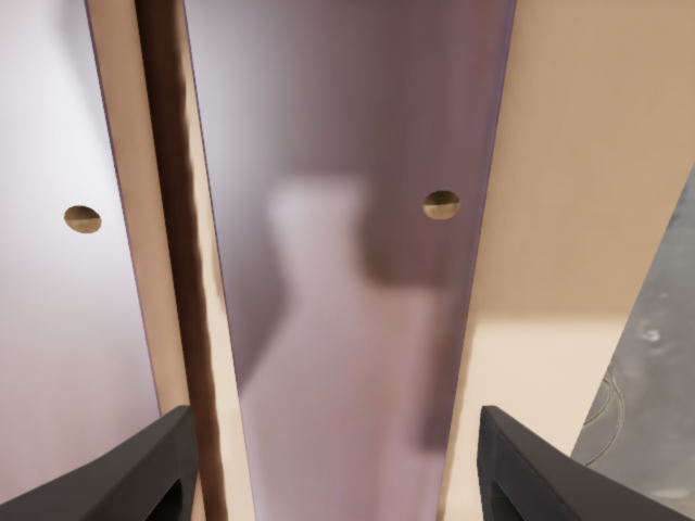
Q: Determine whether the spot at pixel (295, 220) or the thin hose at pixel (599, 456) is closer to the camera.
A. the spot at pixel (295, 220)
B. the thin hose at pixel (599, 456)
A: A
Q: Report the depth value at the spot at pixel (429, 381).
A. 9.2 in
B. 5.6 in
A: B
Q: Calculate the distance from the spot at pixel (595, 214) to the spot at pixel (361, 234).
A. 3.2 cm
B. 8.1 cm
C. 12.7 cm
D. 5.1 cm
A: D
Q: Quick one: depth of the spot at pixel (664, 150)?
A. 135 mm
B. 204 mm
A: A
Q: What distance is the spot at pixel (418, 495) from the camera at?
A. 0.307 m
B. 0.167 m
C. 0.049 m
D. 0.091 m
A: B
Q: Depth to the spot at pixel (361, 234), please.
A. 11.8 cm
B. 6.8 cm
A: A
